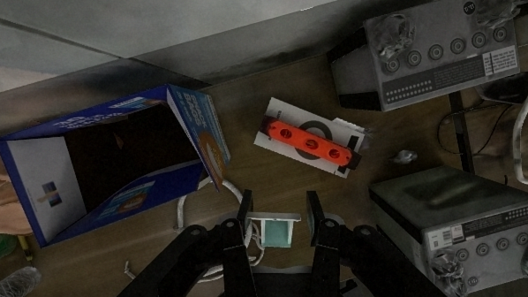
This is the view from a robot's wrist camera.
Ignore everything else; how wide is the grey case at (x=428, y=64)?
A) 0.248 meters
B) 0.139 meters
C) 0.791 meters
D) 0.443 meters
B)
Depth reading at the white bracket?
A) 0.283 meters
B) 0.152 meters
A)
Give the depth of the white product box at (x=309, y=124) relative to the camera.
A) 1.539 meters
B) 0.848 meters
C) 0.467 meters
D) 0.257 meters
C)
